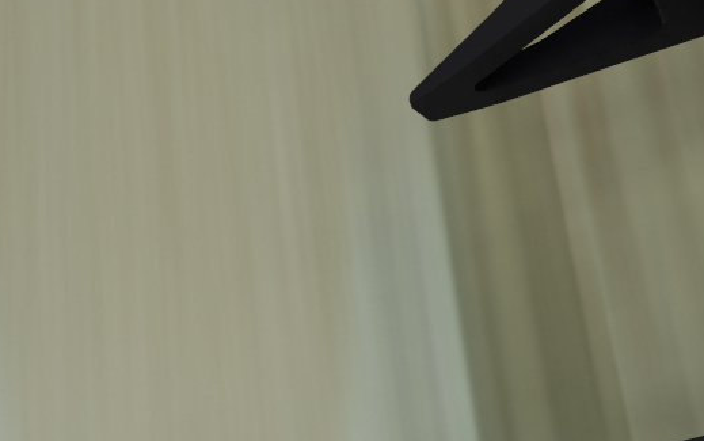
**Question:** does the camera sit more than 6 inches from the spot at pixel (578, 52)
A. No B. Yes
**Answer:** B. Yes

**Question:** Camera distance of the spot at pixel (577, 53)?
A. 31.7 inches B. 17.5 inches C. 57.3 inches D. 9.7 inches
**Answer:** D. 9.7 inches

**Question:** How far off is the spot at pixel (581, 38) from whoever took this picture?
A. 9.8 inches B. 19.3 inches C. 4.9 inches
**Answer:** A. 9.8 inches

**Question:** What is the distance between the camera and the spot at pixel (514, 67)?
A. 28.8 inches B. 20.1 inches C. 14.0 inches D. 9.7 inches
**Answer:** D. 9.7 inches

**Question:** please estimate depth for the spot at pixel (528, 91)
A. 19.4 inches B. 10.0 inches
**Answer:** B. 10.0 inches

**Question:** What is the true 3D distance from the spot at pixel (498, 31) to the spot at pixel (560, 48)?
A. 0.6 inches B. 2.1 inches C. 0.3 inches D. 1.1 inches
**Answer:** D. 1.1 inches

**Question:** What's the depth to the spot at pixel (560, 48)?
A. 37.6 inches B. 19.1 inches C. 74.0 inches D. 9.7 inches
**Answer:** D. 9.7 inches

